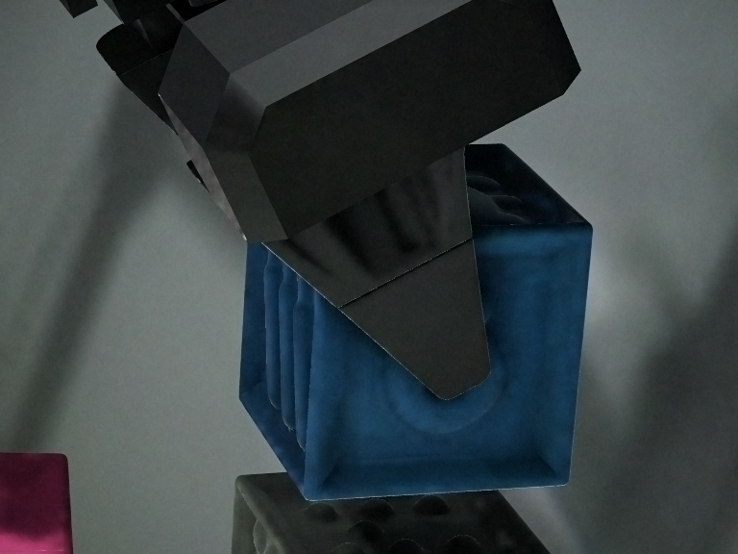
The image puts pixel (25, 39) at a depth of 1857 millimeters.
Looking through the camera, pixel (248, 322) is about 597 millimeters away.
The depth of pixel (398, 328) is 544 millimeters.
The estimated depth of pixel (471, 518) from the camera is 608 millimeters.
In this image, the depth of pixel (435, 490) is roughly 564 millimeters.
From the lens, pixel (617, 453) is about 1566 millimeters away.
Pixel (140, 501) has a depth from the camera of 1862 millimeters.
